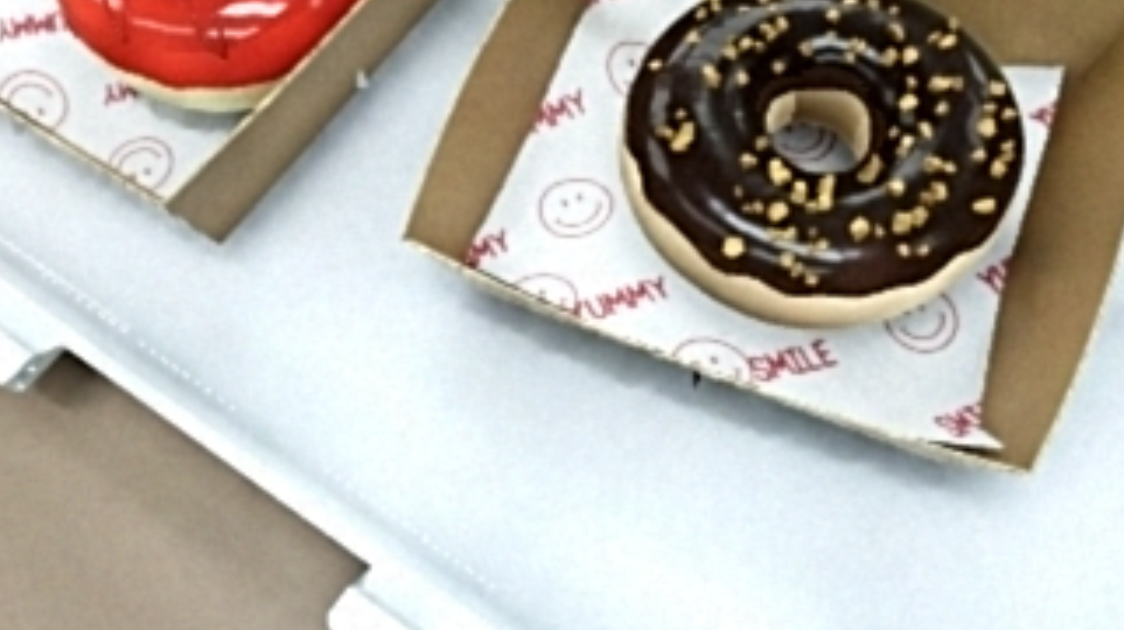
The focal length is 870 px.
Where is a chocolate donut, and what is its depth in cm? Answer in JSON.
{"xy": [922, 204], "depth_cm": 18.8}
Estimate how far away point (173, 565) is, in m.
0.209
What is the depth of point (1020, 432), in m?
0.180
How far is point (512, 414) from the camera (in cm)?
21.3
